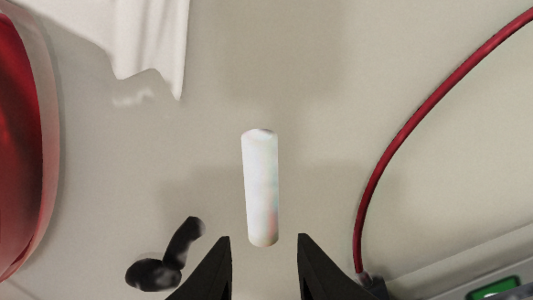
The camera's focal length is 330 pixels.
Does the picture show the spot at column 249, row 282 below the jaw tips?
Yes.
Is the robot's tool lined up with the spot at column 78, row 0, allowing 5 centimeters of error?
No.
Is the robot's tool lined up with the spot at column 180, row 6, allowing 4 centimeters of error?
No.
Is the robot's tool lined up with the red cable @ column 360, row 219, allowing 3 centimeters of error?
No.
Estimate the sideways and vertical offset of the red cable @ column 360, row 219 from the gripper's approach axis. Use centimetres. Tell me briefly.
Shift 4.4 centimeters to the right and 1.0 centimeters down.
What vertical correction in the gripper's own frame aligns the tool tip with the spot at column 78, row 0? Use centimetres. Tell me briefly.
The gripper should go 7.8 centimeters up.
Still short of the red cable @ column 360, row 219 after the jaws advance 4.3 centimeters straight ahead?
No.
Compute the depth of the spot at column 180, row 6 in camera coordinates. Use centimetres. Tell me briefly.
10.6 centimeters.
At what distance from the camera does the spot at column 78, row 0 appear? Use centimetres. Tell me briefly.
Around 9.6 centimeters.
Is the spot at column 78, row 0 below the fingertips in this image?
No.
